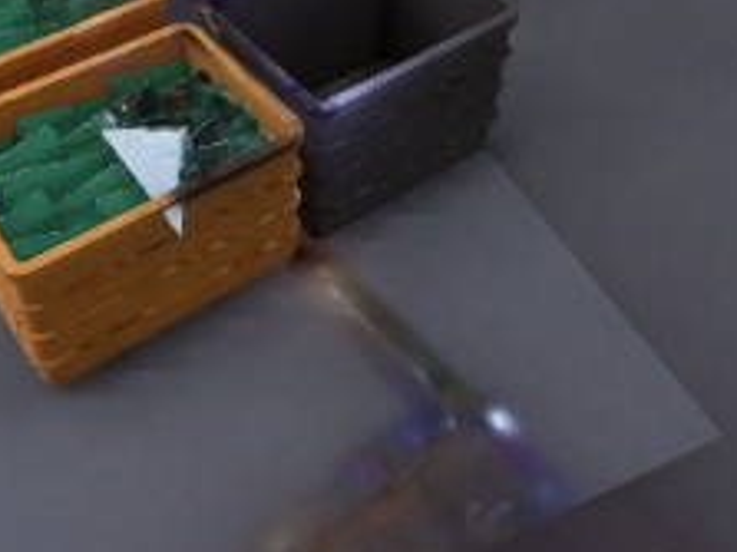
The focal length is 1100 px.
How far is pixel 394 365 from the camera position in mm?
1791

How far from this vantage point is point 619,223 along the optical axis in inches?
79.75

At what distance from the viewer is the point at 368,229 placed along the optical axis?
6.483ft

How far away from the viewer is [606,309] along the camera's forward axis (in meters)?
1.89

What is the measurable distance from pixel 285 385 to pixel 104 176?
43.3 centimetres

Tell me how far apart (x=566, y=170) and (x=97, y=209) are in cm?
91.3

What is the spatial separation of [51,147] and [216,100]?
27.6cm

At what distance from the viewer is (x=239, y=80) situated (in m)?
1.77

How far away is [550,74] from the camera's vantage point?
7.504 ft

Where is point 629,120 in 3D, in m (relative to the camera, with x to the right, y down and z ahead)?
(0.521, -0.311, 2.208)

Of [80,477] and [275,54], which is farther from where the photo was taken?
[275,54]

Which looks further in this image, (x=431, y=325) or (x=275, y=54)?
(x=275, y=54)

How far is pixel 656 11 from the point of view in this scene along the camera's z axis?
8.025ft

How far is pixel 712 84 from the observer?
2294mm

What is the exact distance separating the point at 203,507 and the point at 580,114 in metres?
1.11

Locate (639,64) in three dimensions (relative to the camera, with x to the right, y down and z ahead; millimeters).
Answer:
(571, -447, 2323)

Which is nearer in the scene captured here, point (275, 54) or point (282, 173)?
point (282, 173)

